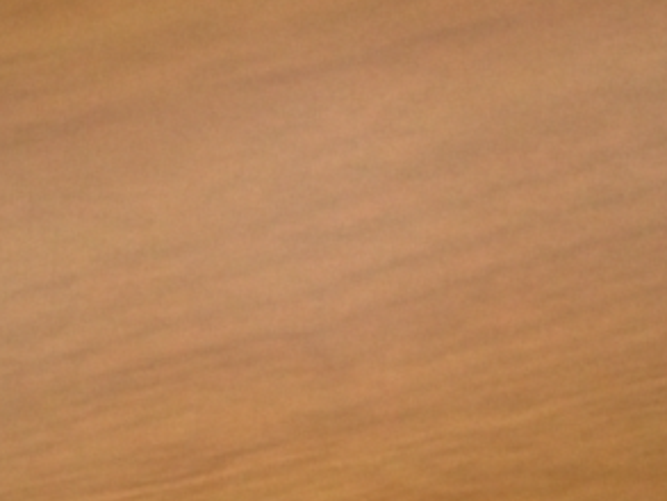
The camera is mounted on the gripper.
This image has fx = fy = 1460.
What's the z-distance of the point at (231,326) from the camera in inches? about 9.1 in
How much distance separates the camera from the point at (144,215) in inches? about 8.6 in
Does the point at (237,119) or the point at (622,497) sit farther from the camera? the point at (622,497)
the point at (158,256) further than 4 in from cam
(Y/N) Y
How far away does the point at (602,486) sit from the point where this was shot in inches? about 9.9 in
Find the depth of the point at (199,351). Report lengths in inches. about 9.2 in
